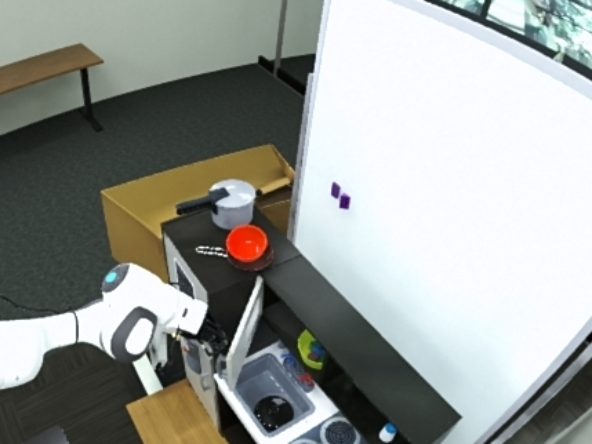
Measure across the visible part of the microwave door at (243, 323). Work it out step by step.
Actual span ~ 27.7 cm
Opposite edges: (223, 379), (261, 277)
Apparent span = sqrt((261 - 223)**2 + (379 - 277)**2) = 109 px
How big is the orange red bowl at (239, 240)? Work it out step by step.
Actual span ~ 9.8 cm
Opposite edges: (230, 234), (263, 251)
Apparent span = sqrt((263 - 230)**2 + (251 - 234)**2) = 37 px
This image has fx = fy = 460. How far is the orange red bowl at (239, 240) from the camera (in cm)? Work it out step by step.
Depth = focal length * actual span / apparent span = 460 * 9.8 / 37 = 121.8 cm
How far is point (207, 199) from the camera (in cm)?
118.4
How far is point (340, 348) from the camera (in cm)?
104.0
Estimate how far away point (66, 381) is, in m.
2.111
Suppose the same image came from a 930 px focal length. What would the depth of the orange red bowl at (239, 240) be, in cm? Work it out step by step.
Depth = focal length * actual span / apparent span = 930 * 9.8 / 37 = 246.3 cm
